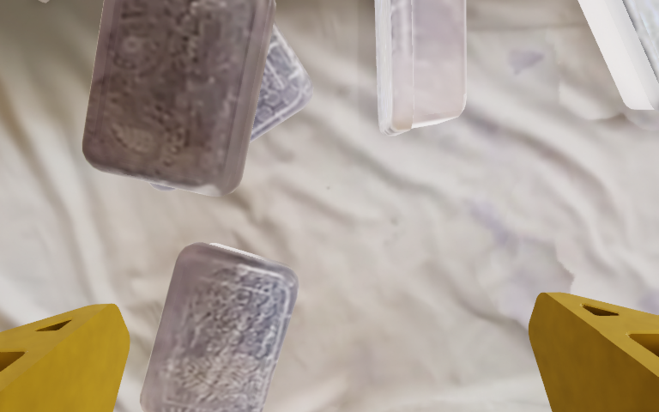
### How far do the fingertips need to slide left or right to match up with the packed box at (424, 81) (inches)?
2.4 inches right, approximately.

### aligned with the point at (444, 75) within 1.6 inches?
no

### What advance is still needed to bring the fingertips level with the packed box at (424, 81) (inches)?
Something like 7.0 inches.

### Estimate how far from the lens the point at (282, 88) is. Report lengths in inches.
I'd say 10.7 inches.

### Give me the range from the camera to the point at (444, 75). Report lengths in inches.
It's 9.6 inches away.

### What is the forward (approach-axis) distance from the jaw tips to the point at (158, 178) (inches)?
5.4 inches or so.

### am I lined up on the point at (282, 88) to within 0.6 inches
no

